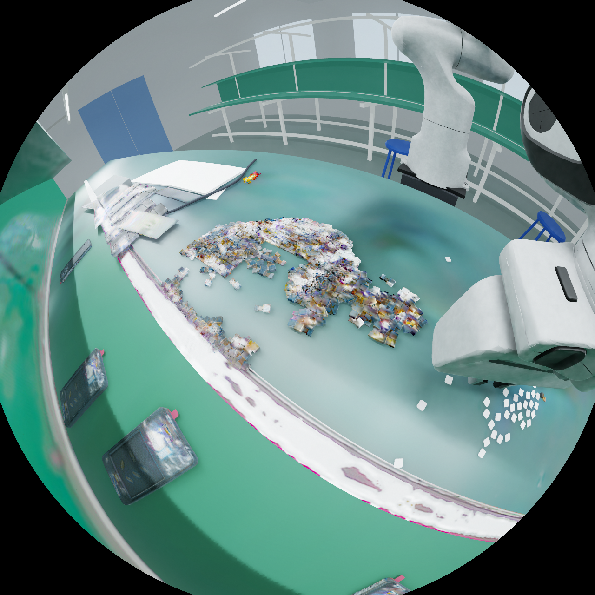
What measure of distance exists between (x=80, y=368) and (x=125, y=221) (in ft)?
1.31

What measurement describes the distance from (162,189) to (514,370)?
79.3cm

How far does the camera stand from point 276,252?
0.30 metres

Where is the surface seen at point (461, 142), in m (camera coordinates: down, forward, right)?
(-0.318, 0.272, 0.336)

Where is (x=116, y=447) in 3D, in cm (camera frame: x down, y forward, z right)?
(21.5, 17.9, -25.9)

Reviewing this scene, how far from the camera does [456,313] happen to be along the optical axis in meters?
0.11

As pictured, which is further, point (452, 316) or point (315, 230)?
point (315, 230)

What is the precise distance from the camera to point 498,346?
2.86 inches

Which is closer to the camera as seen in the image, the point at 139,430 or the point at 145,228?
the point at 139,430

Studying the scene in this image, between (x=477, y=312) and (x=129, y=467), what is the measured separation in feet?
1.33

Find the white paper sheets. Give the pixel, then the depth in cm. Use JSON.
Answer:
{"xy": [195, 174], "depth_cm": 51.3}

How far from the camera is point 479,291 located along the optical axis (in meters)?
0.10

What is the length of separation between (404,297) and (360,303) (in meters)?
0.06

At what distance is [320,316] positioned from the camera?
0.24m

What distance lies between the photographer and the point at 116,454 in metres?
0.17

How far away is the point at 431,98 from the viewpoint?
23.6cm

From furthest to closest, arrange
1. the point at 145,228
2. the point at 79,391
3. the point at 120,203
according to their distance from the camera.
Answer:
1. the point at 120,203
2. the point at 145,228
3. the point at 79,391

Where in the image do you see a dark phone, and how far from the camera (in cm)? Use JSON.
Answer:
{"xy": [76, 398], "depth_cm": 21.8}

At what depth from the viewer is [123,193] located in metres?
0.60
